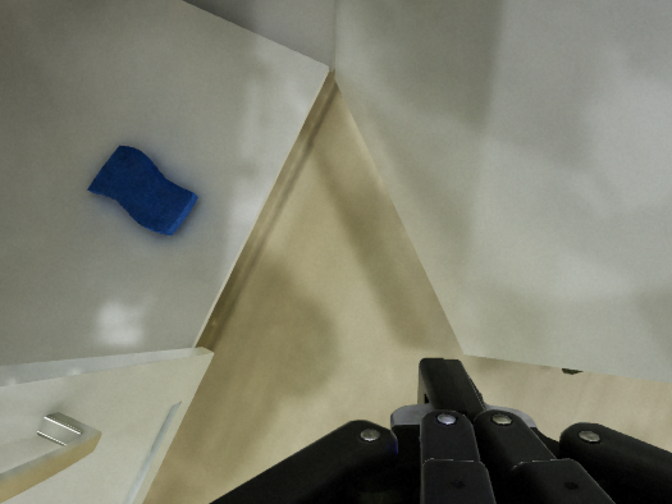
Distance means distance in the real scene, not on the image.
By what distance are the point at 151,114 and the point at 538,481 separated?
715 mm

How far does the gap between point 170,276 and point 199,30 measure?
33.5 centimetres

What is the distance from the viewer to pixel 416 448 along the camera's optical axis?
11.9 cm

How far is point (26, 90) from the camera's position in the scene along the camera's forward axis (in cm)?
71.4

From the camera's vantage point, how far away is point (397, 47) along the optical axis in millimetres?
464

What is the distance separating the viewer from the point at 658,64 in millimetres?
202

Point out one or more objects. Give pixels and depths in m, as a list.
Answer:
- blue sponge (154, 191): 0.670 m

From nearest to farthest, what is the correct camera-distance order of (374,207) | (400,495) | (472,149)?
(400,495)
(472,149)
(374,207)

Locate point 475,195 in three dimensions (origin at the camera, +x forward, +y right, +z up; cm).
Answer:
(43.1, 11.3, 4.6)

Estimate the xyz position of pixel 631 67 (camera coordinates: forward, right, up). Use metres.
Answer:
(0.215, 0.119, 0.074)

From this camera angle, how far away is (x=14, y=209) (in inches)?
27.14

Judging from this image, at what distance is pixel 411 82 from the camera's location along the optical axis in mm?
466

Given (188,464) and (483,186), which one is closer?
(483,186)

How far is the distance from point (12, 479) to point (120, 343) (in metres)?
0.472

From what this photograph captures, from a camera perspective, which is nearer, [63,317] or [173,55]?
[63,317]

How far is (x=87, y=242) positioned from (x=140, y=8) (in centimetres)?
32.3

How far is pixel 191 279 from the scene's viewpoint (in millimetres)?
679

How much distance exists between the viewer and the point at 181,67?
2.372 ft
